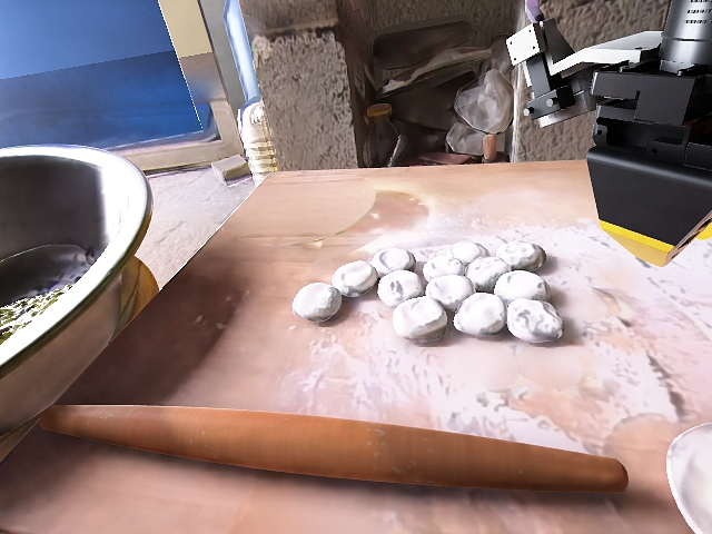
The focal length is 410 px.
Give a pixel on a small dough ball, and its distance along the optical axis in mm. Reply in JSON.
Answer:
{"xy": [408, 324], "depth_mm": 251}

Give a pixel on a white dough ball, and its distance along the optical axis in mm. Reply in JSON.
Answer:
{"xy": [546, 324], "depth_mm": 239}

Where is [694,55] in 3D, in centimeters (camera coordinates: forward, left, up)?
(16.5, -13.7, 8.6)

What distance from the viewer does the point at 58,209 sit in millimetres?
418

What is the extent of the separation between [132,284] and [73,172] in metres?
0.12

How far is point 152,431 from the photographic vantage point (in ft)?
0.66

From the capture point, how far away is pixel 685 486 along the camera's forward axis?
16.8 cm

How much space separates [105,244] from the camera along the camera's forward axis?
405 mm

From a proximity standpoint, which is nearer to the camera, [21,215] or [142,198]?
[142,198]

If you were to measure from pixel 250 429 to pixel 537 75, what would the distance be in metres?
0.24

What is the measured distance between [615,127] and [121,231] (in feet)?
1.03

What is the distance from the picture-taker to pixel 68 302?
0.25 m

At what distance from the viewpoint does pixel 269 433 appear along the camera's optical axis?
0.617ft

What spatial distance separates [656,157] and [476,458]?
153 millimetres

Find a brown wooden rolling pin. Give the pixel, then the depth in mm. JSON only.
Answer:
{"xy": [159, 431], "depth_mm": 200}

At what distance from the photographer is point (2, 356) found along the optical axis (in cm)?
22.0

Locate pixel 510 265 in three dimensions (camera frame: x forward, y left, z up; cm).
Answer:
(29.3, -11.1, 0.1)

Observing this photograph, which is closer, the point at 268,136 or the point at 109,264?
the point at 109,264

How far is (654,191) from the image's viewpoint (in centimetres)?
18.1

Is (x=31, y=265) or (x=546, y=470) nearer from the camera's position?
(x=546, y=470)
